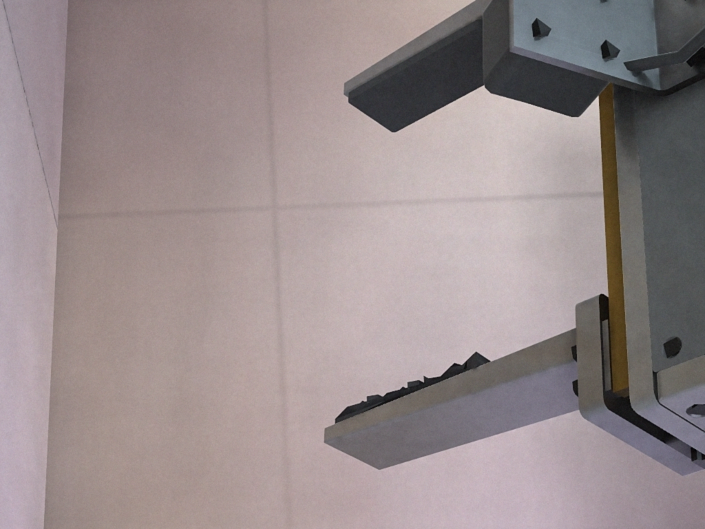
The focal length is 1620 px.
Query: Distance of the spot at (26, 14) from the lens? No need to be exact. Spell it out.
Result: one hundred thirty-four centimetres
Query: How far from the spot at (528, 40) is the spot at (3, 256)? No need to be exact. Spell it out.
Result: ninety centimetres
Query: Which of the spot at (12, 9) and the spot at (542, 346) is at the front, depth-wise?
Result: the spot at (542, 346)
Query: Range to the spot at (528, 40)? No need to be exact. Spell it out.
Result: thirty-three centimetres
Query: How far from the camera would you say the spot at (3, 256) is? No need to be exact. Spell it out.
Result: one hundred eighteen centimetres
